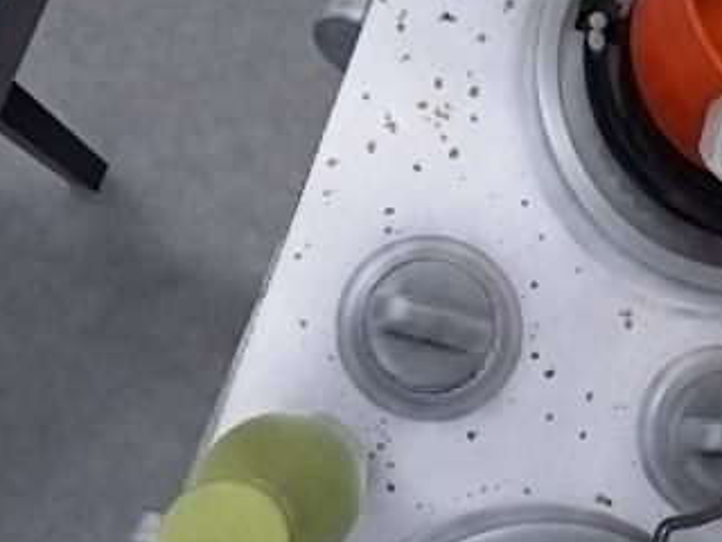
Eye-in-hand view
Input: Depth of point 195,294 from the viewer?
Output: Close to 0.819m.
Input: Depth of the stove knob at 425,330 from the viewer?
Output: Close to 0.178m.
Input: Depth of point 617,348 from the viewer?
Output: Close to 0.195m.
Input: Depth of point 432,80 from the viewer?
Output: Close to 0.213m.
